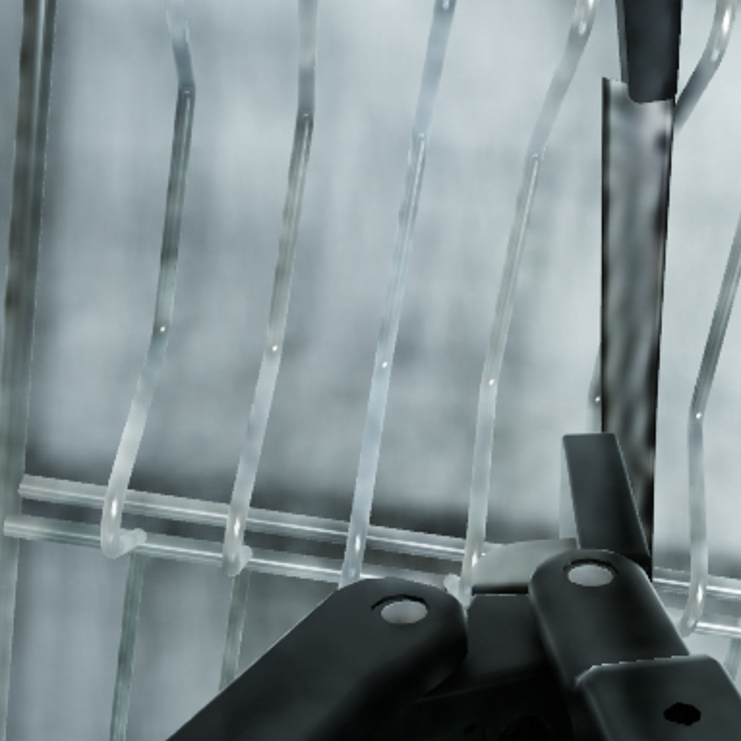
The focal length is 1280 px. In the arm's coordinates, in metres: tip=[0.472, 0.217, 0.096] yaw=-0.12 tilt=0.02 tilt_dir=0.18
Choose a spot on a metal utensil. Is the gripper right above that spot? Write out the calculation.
Metal utensil: pixel (635, 134)
Going straight down, the gripper lands at: (625, 310)
Offset right in the image ≈ 0.001 m
Offset up in the image ≈ 0.035 m
Image right, in the arm's axes = (cos(yaw), sin(yaw)) = (cos(-0.12), sin(-0.12)) = (0.993, -0.120)
Image up, in the arm's axes = (-sin(yaw), cos(yaw)) = (0.120, 0.993)
Move = offset right × image right + offset up × image up = 0.001 × (0.993, -0.120) + 0.035 × (0.120, 0.993) = (0.005, 0.035) m
Goal = tip + move = (0.472, 0.217) + (0.005, 0.035) = (0.477, 0.252) m
Distance to move = √(0.005² + 0.035²) = 0.035 m
Lined up (within 0.02 m)? 0.035 ≥ 0.02, so no
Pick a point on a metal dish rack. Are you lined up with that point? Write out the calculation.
Metal dish rack: pixel (0, 534)
Going straight down, the gripper lands at: (625, 310)
Offset right in the image ≈ -0.136 m
Offset up in the image ≈ -0.056 m
Image right, in the arm's axes = (cos(yaw), sin(yaw)) = (cos(-0.12), sin(-0.12)) = (0.993, -0.120)
Image up, in the arm's axes = (-sin(yaw), cos(yaw)) = (0.120, 0.993)
Move = offset right × image right + offset up × image up = -0.136 × (0.993, -0.120) + (-0.056) × (0.120, 0.993) = (-0.142, -0.039) m
Goal = tip + move = (0.472, 0.217) + (-0.142, -0.039) = (0.330, 0.178) m
Distance to move = √((-0.142)² + (-0.039)²) = 0.147 m
Lined up (within 0.02 m)? 0.147 ≥ 0.02, so no
